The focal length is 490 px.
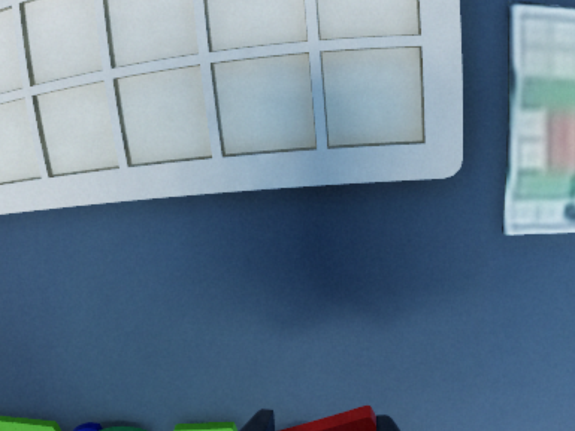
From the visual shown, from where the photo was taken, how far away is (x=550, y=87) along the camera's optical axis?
11.9 centimetres

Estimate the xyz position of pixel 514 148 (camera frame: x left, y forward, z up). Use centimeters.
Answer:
(-6.3, 12.7, 1.9)

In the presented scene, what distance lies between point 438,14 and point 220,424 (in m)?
0.158

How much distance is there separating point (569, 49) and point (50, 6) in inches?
5.84

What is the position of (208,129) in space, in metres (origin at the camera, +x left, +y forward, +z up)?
(0.022, 0.134, 0.024)

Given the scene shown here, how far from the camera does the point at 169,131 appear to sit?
13.6cm

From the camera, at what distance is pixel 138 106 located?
0.134 metres

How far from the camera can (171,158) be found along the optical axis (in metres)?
0.138

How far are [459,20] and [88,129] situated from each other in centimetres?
10.8

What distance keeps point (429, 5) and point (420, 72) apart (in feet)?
0.060

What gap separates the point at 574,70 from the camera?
0.116 m

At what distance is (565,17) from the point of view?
0.366 feet

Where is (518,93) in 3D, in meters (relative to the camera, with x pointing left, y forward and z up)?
(-0.062, 0.121, 0.034)

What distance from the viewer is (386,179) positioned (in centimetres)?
13.1

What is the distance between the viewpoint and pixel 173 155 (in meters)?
0.138

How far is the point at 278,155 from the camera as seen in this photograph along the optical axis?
0.433 feet

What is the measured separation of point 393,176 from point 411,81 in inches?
1.03
